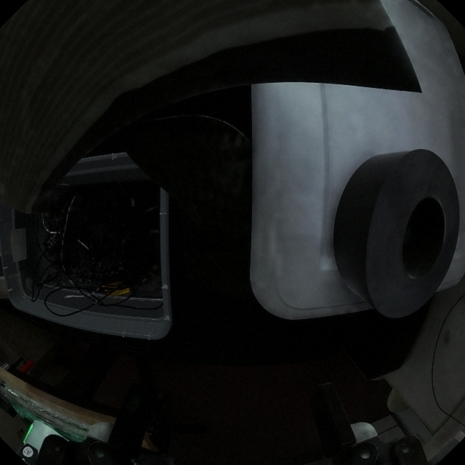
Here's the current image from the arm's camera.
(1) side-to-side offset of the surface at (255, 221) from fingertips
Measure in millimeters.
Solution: Right 18 mm.
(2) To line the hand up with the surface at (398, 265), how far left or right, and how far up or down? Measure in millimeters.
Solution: Right 131 mm, up 43 mm.
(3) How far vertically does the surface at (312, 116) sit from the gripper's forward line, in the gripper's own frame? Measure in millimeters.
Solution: Up 156 mm.
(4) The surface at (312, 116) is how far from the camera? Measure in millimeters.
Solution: 149 mm.
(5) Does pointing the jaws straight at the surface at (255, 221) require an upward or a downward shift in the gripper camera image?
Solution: Up.
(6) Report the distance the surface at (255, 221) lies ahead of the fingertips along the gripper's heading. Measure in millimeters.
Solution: 97 mm.
